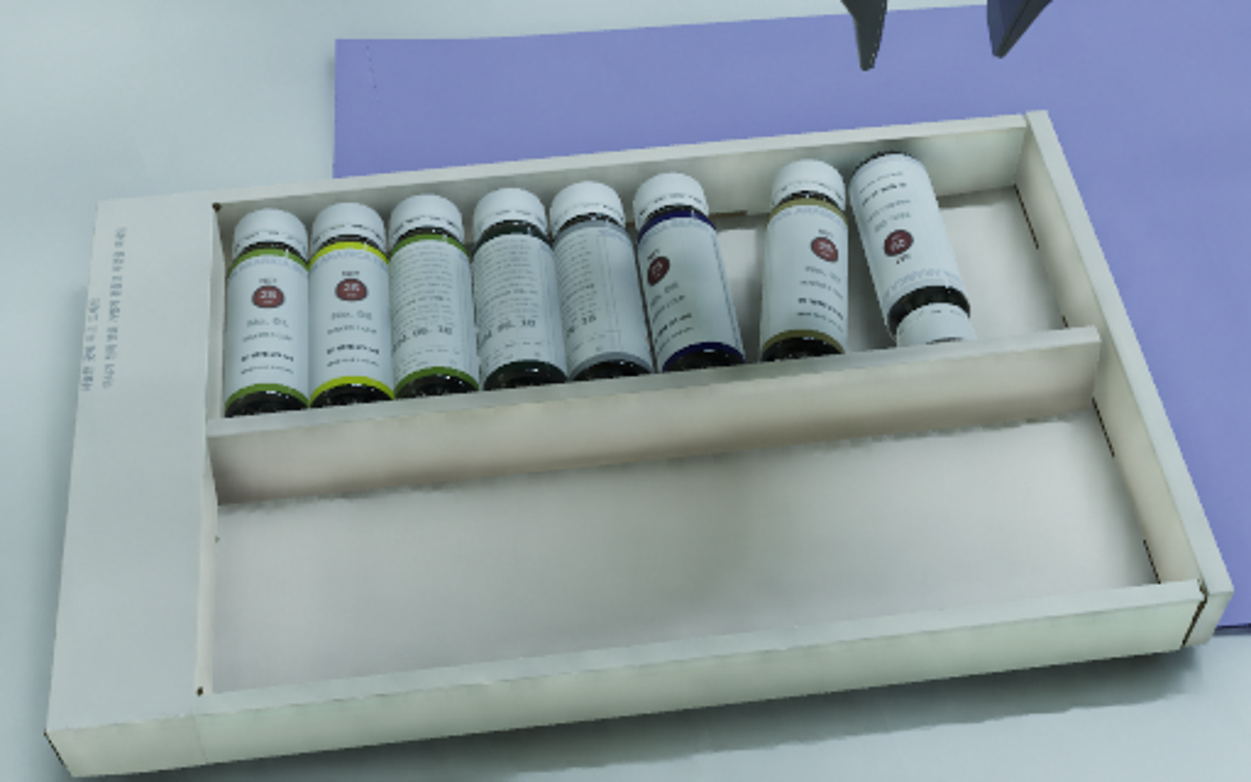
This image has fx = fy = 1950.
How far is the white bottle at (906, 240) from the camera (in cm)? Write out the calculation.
True span ≈ 2.4 cm
Edges: (865, 253), (945, 229)
Span in pixels = √((945 - 865)² + (253 - 229)²) = 84 px
Distance = focal length · true span / span in pixels = 1950 · 2.4 / 84 = 55.7 cm
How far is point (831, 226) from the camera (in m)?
0.563
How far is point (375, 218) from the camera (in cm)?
57.6
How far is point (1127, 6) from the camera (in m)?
0.664
